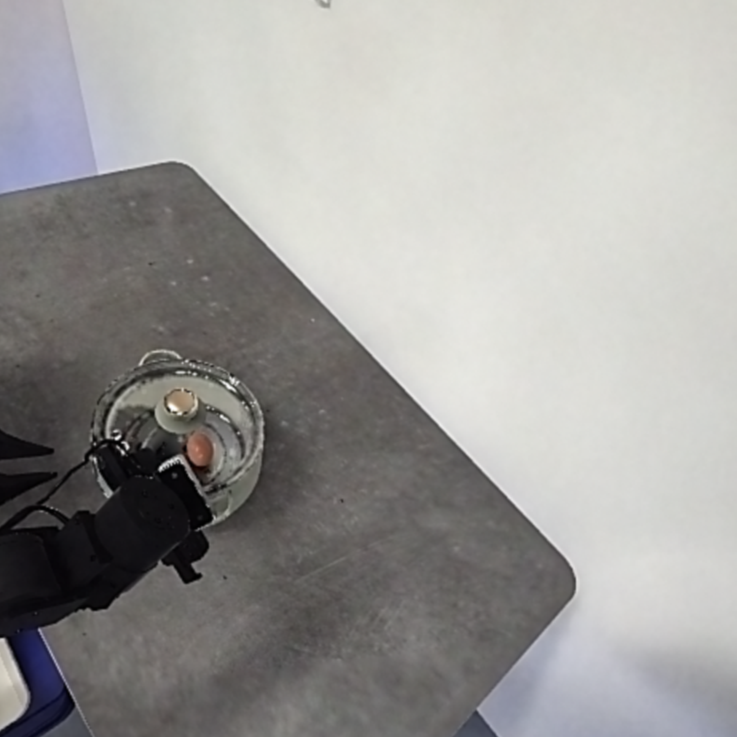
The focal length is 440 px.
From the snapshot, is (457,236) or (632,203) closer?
(632,203)

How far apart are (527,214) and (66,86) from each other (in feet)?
5.433

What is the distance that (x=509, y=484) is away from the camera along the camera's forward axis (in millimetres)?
858

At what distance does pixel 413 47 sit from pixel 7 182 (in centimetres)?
158.7

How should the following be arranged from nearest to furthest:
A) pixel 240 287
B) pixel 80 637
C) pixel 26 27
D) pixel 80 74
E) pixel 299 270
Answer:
pixel 80 637 < pixel 240 287 < pixel 299 270 < pixel 26 27 < pixel 80 74

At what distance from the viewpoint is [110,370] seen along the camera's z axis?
758 millimetres

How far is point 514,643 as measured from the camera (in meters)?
0.675

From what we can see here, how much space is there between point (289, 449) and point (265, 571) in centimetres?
23.0

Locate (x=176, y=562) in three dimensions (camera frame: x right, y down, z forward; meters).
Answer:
(-0.201, 0.200, 0.391)

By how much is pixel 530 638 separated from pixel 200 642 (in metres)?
0.527

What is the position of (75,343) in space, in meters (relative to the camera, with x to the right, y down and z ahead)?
(-0.563, -0.044, 0.771)

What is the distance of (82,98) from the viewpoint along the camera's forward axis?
1583 millimetres

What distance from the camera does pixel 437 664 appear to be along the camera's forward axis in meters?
0.612

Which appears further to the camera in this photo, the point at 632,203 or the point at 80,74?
the point at 80,74

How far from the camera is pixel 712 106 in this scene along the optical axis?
54.3 centimetres

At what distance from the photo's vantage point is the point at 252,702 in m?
0.493

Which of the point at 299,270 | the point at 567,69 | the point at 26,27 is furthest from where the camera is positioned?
the point at 26,27

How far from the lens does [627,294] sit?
0.636 meters

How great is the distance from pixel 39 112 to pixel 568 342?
180.3 centimetres

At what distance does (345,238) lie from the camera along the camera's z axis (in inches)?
36.98

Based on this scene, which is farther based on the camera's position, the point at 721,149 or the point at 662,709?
the point at 662,709

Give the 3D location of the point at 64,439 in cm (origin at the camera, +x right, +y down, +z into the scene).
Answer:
(-51.3, 11.8, 64.3)

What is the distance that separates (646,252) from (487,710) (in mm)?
1283
